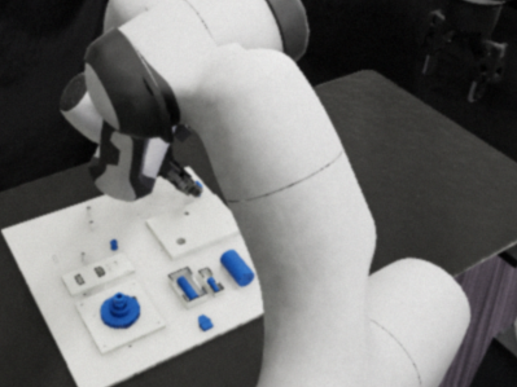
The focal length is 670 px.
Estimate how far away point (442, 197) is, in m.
1.32
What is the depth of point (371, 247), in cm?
55.1
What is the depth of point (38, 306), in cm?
106.8
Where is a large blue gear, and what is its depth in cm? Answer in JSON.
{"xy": [122, 317], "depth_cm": 103.0}
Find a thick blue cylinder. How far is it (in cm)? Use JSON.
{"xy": [240, 265], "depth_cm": 110.6}
